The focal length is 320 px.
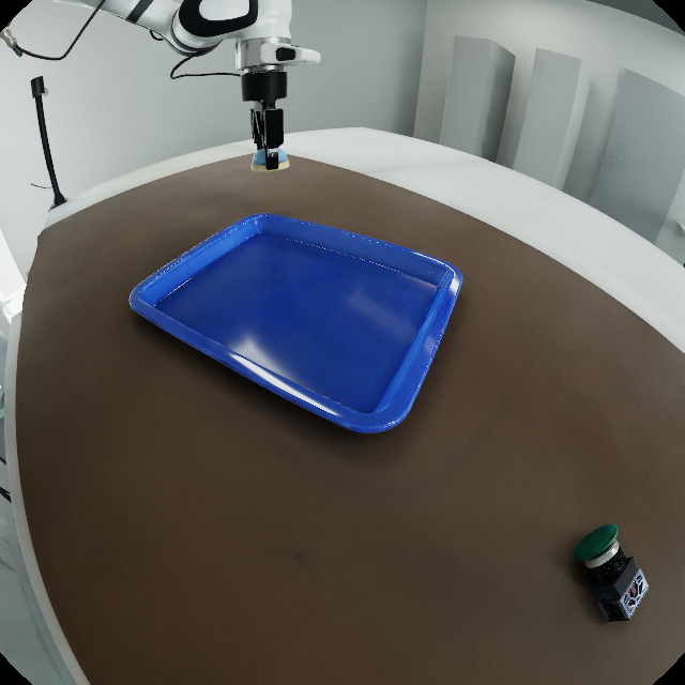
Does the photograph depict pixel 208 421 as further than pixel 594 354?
No

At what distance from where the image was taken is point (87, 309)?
33.0 cm

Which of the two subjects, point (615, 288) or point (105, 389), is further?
point (615, 288)

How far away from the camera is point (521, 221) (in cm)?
60.7

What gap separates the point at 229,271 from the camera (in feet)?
1.27

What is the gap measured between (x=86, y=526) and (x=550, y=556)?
351mm

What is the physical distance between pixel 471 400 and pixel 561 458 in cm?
10.2

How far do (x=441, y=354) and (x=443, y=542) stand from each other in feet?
0.58

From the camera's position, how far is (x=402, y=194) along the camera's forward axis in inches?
25.00

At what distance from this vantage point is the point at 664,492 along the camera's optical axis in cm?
17.8

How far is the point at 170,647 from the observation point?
0.11 m

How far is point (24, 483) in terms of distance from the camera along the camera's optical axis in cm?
16.4

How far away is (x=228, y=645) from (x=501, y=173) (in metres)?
1.33

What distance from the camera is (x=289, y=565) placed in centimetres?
16.7

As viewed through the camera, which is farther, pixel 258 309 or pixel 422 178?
pixel 422 178

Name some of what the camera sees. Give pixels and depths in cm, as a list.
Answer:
- blue tray (323, 334): 31.1 cm
- green button (603, 556): 13.3 cm

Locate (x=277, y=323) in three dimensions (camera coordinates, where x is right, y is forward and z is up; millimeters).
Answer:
(-66, 319, 19)

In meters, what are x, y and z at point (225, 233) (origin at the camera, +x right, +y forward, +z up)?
(-0.167, 0.415, 0.155)
